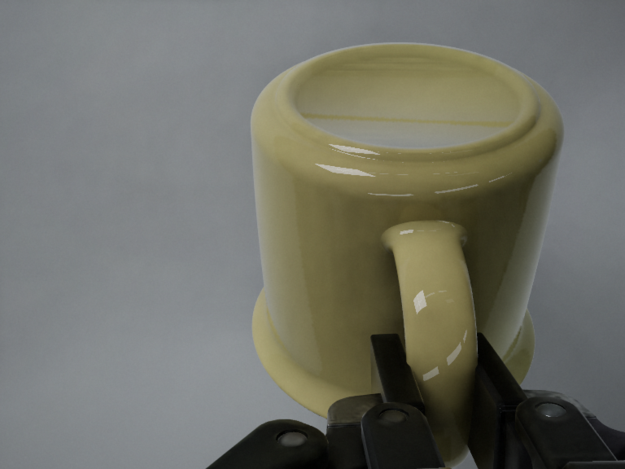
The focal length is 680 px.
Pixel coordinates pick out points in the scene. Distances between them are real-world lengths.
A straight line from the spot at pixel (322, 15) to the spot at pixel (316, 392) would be 16.0 centimetres long.
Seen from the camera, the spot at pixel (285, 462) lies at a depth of 10.9 centimetres.
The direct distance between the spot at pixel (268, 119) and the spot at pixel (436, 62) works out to 6.1 centimetres.
